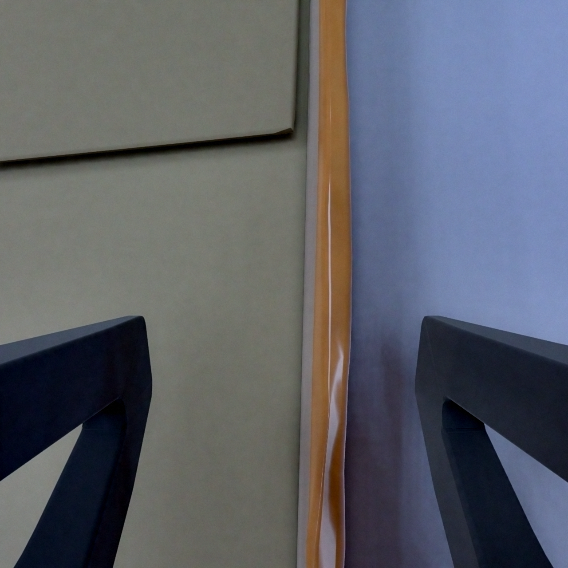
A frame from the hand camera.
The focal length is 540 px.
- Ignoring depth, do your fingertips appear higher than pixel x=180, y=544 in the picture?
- Yes
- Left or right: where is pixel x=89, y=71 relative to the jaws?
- Left
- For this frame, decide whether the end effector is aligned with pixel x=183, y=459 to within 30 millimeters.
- No
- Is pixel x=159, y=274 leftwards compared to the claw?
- Yes
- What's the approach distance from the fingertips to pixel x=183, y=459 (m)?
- 0.025 meters
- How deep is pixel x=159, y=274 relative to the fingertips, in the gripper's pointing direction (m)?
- 0.054 meters
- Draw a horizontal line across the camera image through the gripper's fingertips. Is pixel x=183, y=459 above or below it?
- Below
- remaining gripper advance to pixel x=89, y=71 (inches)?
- 3.3 inches
